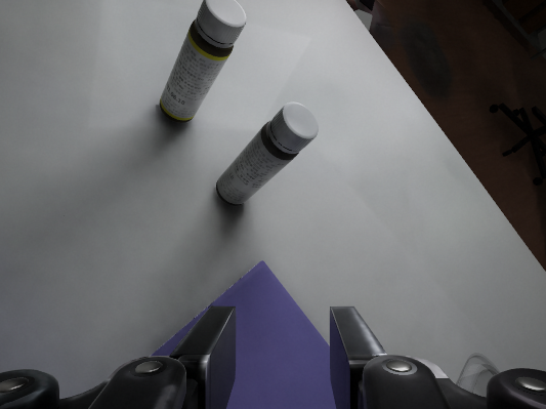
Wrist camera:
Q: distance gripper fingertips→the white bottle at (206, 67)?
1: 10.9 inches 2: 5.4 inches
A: 2
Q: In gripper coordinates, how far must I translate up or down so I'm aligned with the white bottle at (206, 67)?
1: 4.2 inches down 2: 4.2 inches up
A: 2
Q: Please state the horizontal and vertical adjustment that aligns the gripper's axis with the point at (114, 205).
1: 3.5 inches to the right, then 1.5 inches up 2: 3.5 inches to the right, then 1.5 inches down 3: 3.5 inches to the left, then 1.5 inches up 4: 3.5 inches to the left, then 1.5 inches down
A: 3
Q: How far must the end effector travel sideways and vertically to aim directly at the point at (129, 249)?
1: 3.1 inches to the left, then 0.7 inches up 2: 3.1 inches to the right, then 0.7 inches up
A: 1
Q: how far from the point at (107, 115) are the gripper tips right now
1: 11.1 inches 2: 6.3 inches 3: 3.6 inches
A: 2
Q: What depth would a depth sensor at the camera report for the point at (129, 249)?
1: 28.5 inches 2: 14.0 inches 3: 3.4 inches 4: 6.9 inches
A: 4
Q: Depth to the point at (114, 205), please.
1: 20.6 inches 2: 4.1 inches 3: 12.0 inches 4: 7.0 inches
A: 4
